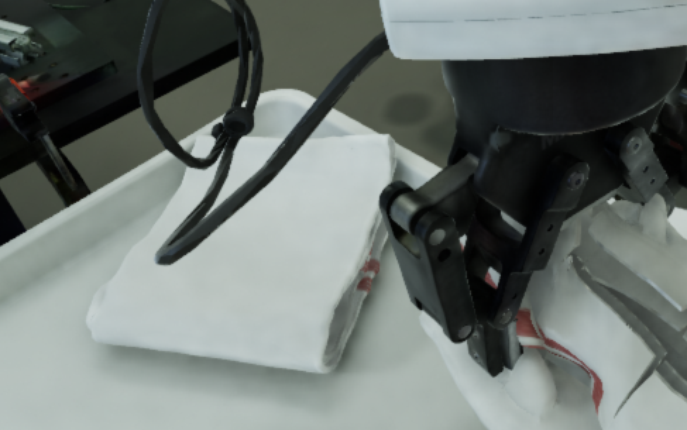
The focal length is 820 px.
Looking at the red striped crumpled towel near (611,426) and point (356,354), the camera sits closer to the red striped crumpled towel near (611,426).
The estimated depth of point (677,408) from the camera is 25.6 cm.
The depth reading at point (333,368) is 43.4 cm.
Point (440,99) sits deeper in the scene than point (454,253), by 162.1 cm.
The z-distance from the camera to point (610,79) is 21.9 cm.
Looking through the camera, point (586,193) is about 27.9 cm away.
